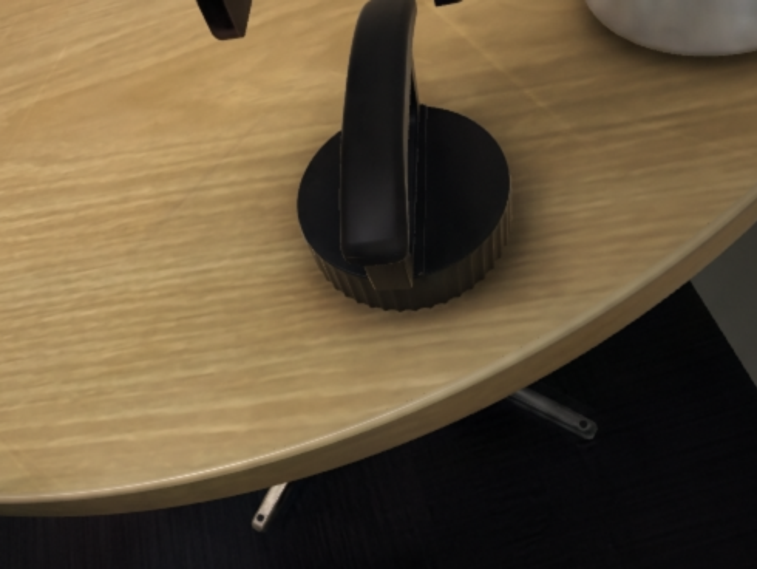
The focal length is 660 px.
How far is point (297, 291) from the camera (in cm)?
22.6
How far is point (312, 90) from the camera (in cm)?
26.8
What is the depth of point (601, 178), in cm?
21.5
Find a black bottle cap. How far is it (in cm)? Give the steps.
Position in the image: (410, 220)
Edges: (298, 216), (467, 117)
Size in the image = sqrt((467 - 298)^2 + (216 - 117)^2) = 196 px
True size: about 6.4 cm
Depth = focal length * true size / size in the image = 660 * 6.4 / 196 = 21.6 cm
